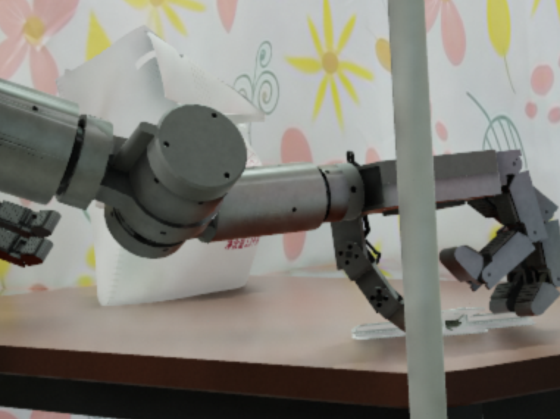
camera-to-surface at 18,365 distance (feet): 6.0
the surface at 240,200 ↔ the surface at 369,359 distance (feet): 0.5
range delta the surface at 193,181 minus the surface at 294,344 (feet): -0.8
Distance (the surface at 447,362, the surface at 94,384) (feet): 1.4
